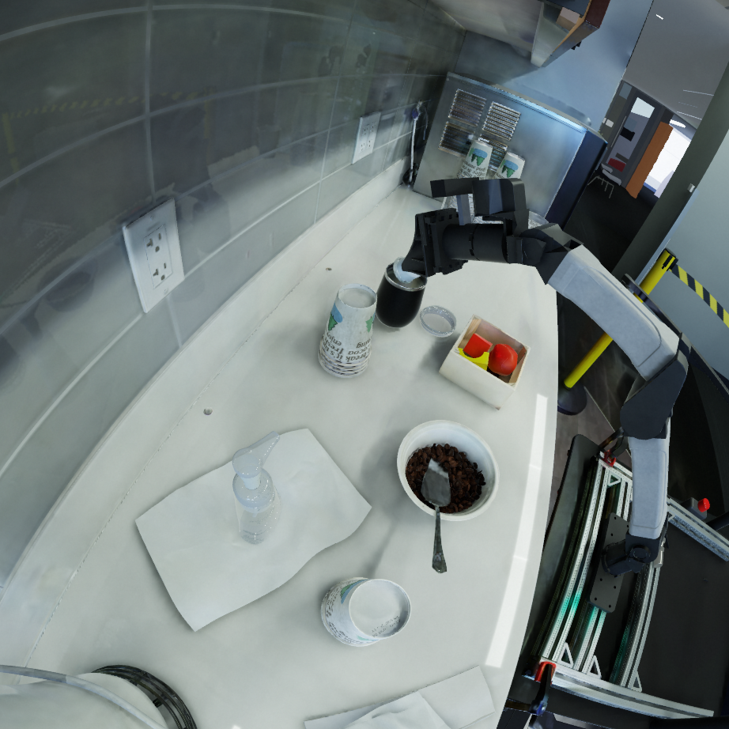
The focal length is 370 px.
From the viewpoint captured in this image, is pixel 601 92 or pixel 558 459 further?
pixel 558 459

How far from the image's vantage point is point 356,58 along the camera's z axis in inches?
20.06

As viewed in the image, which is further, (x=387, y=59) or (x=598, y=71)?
(x=598, y=71)

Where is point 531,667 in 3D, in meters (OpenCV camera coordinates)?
(0.265, 0.487, 0.410)

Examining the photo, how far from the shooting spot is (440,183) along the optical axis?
1.515 feet

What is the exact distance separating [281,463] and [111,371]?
0.845 ft

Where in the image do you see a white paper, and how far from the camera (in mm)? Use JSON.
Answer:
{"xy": [230, 579], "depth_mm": 381}

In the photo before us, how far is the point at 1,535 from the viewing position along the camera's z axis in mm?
217

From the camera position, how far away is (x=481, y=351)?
2.227ft

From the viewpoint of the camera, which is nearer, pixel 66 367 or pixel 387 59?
pixel 66 367

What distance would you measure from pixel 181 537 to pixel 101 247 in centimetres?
35.1

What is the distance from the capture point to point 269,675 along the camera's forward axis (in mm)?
321

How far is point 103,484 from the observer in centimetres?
37.6

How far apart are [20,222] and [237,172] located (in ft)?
0.956

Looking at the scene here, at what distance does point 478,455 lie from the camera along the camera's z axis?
529 mm

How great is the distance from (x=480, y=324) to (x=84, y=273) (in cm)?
66.2

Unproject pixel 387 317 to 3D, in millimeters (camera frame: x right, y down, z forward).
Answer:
(42, -88, 687)

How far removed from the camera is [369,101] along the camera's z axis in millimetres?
662
